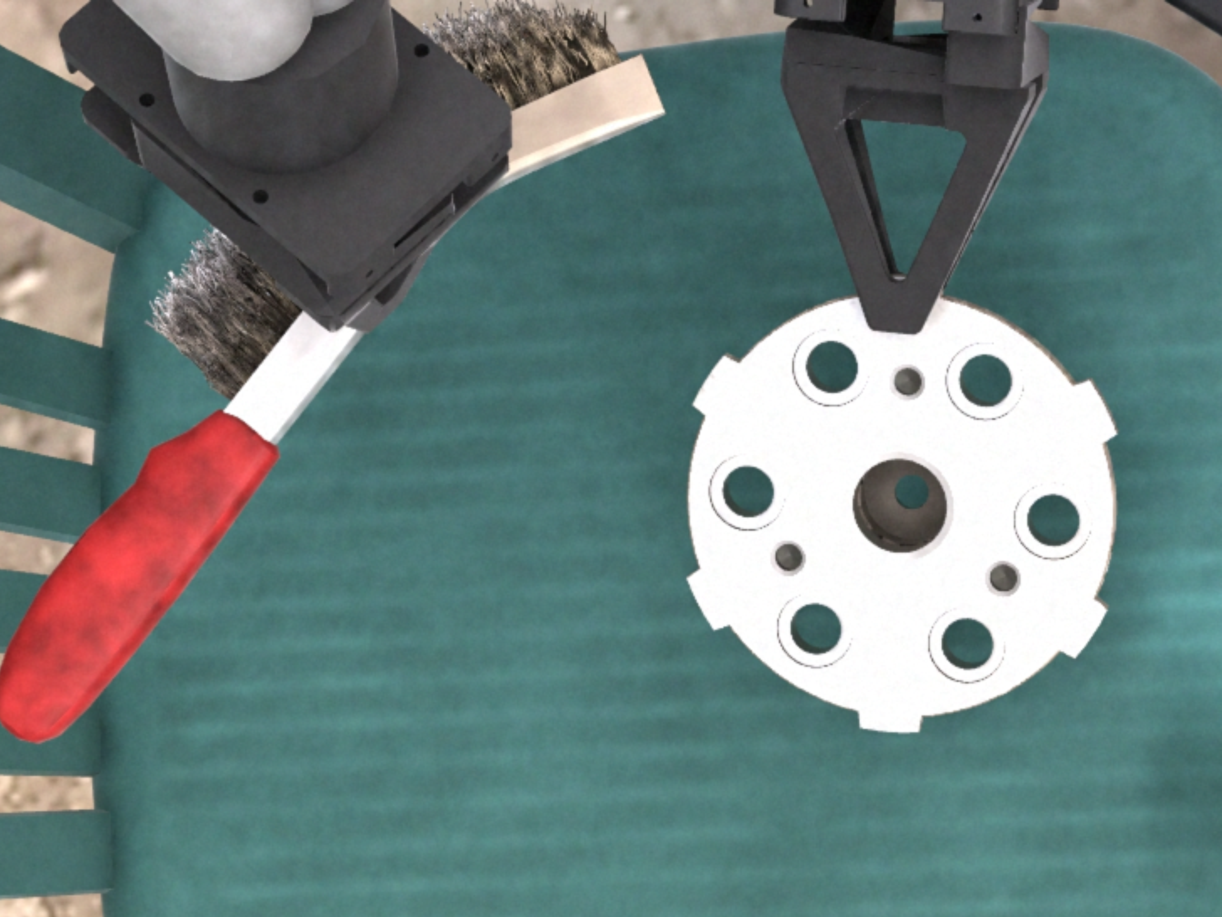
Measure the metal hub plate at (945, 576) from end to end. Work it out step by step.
Real size ~ 12.1 cm
Opposite edges: (688, 507), (1115, 514)
Size in the image = sqrt((1115 - 688)**2 + (514 - 507)**2) = 427 px
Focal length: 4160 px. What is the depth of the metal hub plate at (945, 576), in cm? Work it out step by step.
Depth = focal length * real size / size in the image = 4160 * 12.1 / 427 = 117.9 cm
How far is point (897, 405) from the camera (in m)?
1.157
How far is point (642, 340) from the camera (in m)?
1.267
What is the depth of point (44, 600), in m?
1.128
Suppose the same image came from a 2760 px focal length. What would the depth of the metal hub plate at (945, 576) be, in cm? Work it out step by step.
Depth = focal length * real size / size in the image = 2760 * 12.1 / 427 = 78.2 cm
